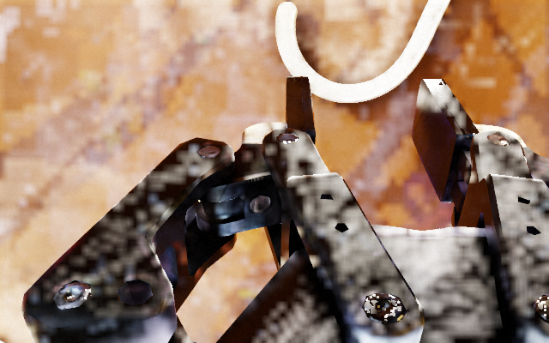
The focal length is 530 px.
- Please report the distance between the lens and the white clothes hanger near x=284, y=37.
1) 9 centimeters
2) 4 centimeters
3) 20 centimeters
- 3)
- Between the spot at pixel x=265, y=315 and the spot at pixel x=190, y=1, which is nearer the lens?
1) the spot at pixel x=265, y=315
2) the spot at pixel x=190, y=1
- 1)
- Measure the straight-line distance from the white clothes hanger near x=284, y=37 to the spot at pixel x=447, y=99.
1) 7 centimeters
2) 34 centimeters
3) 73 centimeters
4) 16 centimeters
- 1)
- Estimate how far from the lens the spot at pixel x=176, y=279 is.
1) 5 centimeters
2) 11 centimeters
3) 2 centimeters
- 2)
